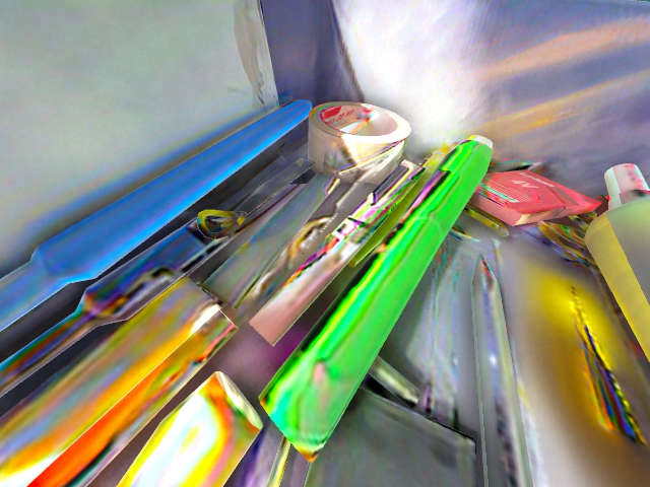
| distance the point at (209, 84) to the slender pointed rod located at (516, 466) | 124 mm |
| the tape roll located at (344, 150) to the red battery located at (513, 206) straight line | 69 mm |
| depth reading for the tape roll located at (344, 150) | 86 mm |
| additional distance the point at (260, 164) beyond the red battery located at (513, 206) | 31 mm |
| the slender pointed rod located at (516, 466) observed depth | 36 mm |
| range the point at (509, 196) to the point at (347, 245) | 74 mm |
| camera depth of the point at (354, 215) | 68 mm |
